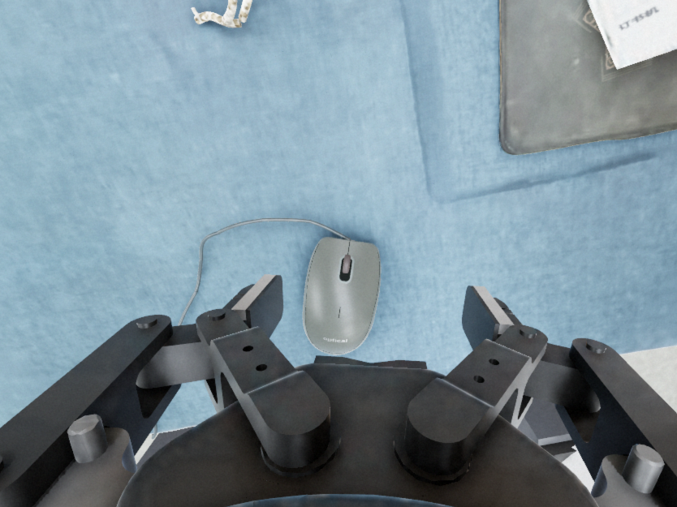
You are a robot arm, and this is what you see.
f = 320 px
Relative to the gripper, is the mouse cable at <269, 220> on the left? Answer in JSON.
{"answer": true}

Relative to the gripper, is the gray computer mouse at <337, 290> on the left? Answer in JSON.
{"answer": true}

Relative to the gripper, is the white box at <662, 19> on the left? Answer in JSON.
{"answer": false}

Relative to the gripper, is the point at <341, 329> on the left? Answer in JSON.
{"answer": true}

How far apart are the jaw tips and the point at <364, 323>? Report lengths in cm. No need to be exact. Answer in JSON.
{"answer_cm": 11}

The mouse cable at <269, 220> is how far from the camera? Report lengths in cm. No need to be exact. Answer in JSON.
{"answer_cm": 24}

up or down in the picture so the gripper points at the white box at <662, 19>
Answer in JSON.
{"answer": "up"}

